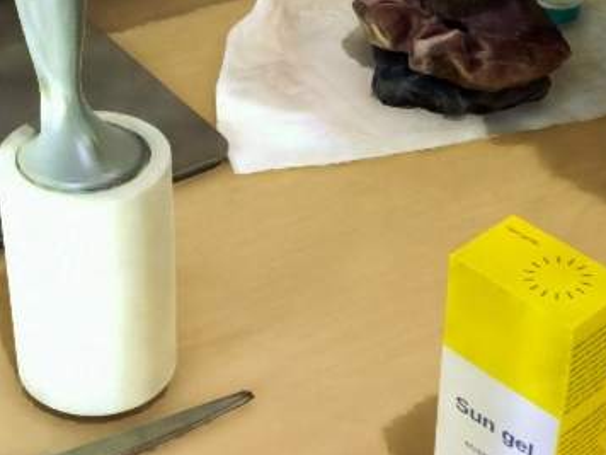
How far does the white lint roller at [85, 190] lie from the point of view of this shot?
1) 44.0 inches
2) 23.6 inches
2
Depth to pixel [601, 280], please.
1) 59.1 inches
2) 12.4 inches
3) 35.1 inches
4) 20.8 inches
4
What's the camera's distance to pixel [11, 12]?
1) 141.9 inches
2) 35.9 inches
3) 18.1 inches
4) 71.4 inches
2
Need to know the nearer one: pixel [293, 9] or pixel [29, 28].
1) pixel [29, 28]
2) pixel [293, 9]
1
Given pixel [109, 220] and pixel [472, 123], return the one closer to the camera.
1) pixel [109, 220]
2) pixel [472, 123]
1
